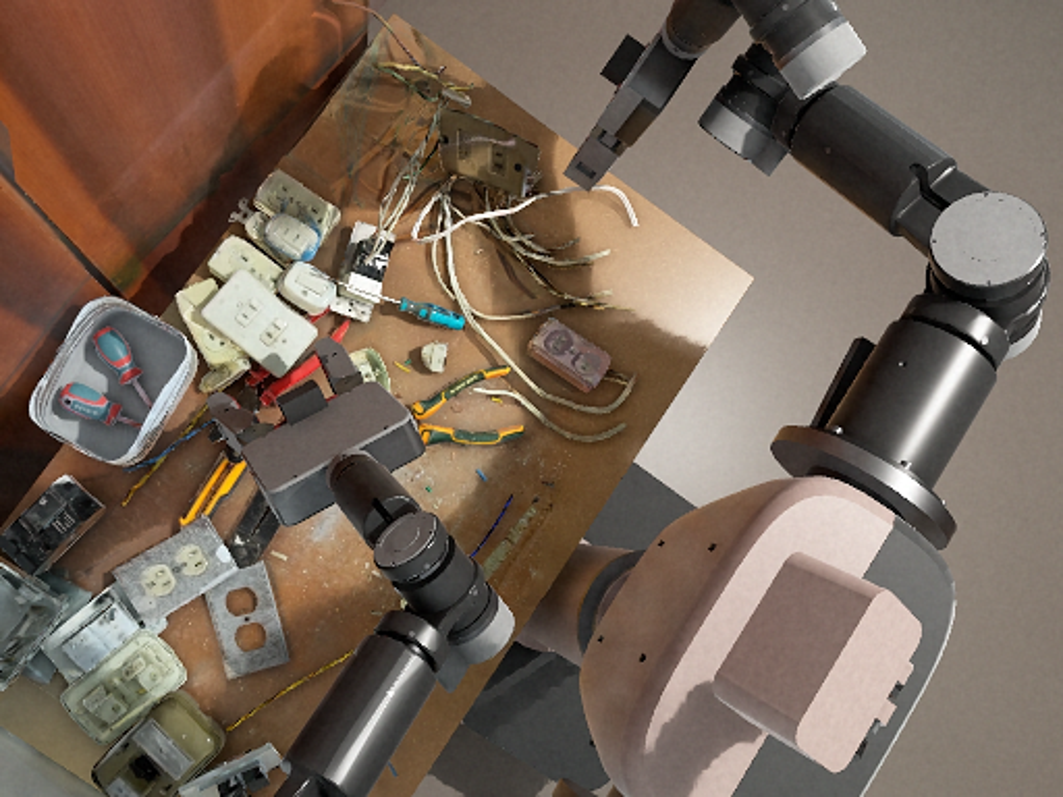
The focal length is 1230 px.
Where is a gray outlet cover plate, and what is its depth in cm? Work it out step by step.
Position in the image: (177, 573)
Edge pixels: (128, 599), (221, 543)
Size in the image = √((221 − 128)² + (599 − 543)²) = 109 px
Physical size ≈ 11.4 cm
Depth = focal length × physical size ÷ size in the image = 1230 × 11.4 ÷ 109 = 128.6 cm
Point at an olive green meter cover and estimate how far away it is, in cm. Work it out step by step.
Position in the image: (158, 771)
Edge pixels: (130, 728), (184, 782)
Size in the image = √((184 − 130)² + (782 − 728)²) = 76 px
Physical size ≈ 8.0 cm
Depth = focal length × physical size ÷ size in the image = 1230 × 8.0 ÷ 76 = 129.5 cm
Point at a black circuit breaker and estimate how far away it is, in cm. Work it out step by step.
Position in the image: (28, 538)
Edge pixels: (14, 562), (87, 489)
Size in the image = √((87 − 14)² + (562 − 489)²) = 103 px
Physical size ≈ 10.3 cm
Depth = focal length × physical size ÷ size in the image = 1230 × 10.3 ÷ 103 = 123.0 cm
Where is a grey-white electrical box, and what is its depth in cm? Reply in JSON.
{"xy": [67, 650], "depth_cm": 130.1}
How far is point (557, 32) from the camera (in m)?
2.29
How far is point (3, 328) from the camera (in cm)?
115.6
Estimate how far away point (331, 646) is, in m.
1.38
